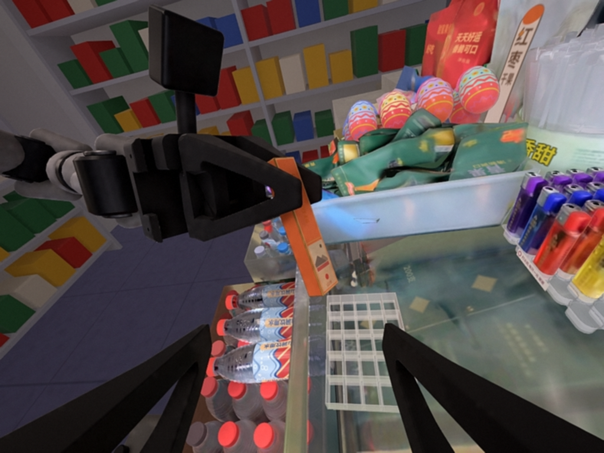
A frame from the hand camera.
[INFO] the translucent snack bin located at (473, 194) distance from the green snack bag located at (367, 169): 4.8 inches
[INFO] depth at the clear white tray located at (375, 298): 10.0 inches
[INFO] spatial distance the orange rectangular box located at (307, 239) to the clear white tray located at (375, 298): 6.2 inches
